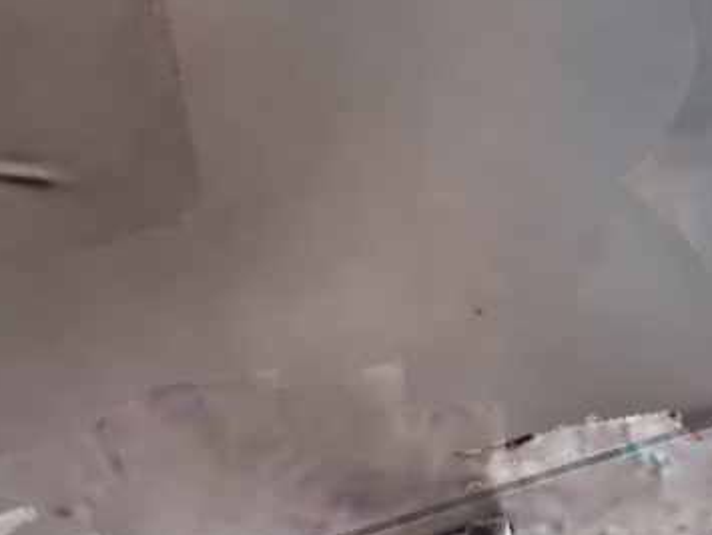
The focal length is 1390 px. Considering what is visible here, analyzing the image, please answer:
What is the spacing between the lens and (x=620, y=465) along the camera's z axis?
1.19m

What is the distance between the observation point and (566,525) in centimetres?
120.8

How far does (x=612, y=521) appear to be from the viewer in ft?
3.97

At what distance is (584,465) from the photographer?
3.888 ft

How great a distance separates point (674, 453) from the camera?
118.4 cm

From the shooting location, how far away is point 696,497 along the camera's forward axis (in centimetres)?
120.4

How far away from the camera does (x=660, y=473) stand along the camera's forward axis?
46.90 inches
